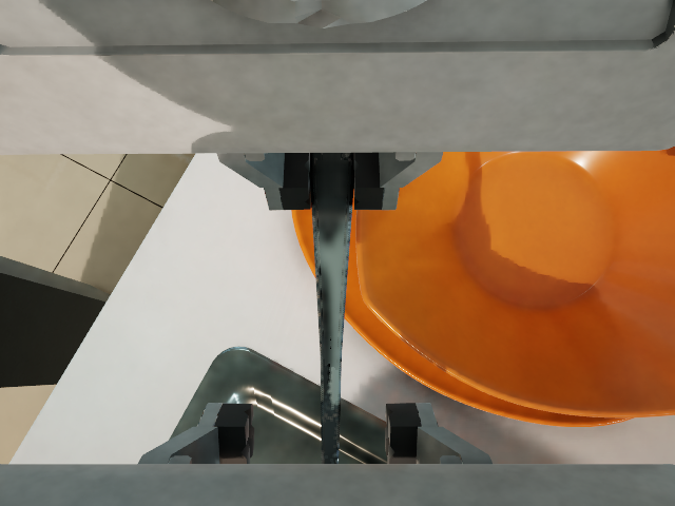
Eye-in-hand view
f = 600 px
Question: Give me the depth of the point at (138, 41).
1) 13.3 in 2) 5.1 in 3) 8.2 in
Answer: 2) 5.1 in

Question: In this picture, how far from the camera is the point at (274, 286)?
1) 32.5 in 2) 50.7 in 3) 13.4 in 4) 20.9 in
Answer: 3) 13.4 in

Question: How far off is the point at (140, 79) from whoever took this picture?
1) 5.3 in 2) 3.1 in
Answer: 1) 5.3 in

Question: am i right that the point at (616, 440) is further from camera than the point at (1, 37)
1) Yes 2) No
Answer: 1) Yes

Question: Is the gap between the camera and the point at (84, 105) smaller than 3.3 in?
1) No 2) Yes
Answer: 1) No

